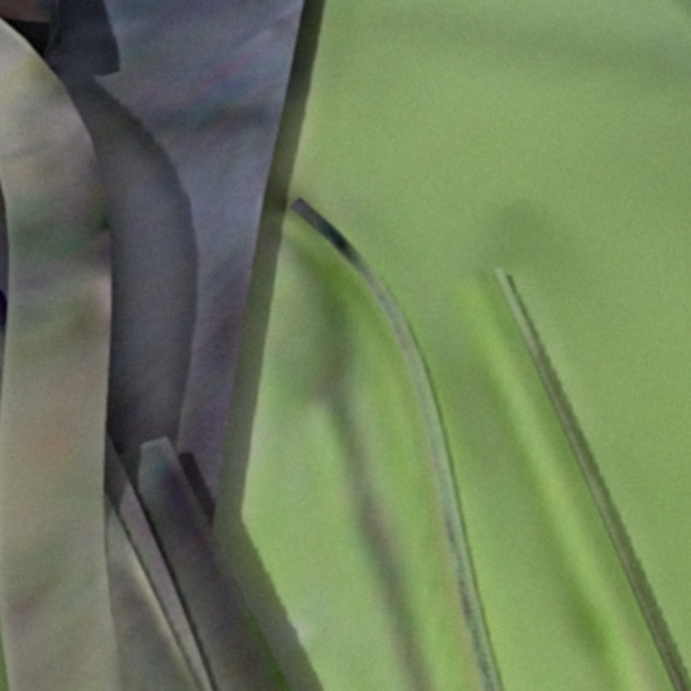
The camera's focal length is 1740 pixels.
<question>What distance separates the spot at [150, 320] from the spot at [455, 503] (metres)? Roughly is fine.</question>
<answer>0.07 m</answer>
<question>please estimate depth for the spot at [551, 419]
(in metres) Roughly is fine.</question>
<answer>0.36 m</answer>
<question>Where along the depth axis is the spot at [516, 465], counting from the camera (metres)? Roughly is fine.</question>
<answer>0.36 m</answer>
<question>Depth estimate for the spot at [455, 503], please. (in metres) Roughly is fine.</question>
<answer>0.35 m</answer>
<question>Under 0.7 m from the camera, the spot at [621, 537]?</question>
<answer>Yep</answer>
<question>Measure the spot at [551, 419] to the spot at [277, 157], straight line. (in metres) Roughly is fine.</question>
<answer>0.08 m</answer>
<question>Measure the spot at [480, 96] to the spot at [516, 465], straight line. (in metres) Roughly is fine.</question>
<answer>0.09 m</answer>
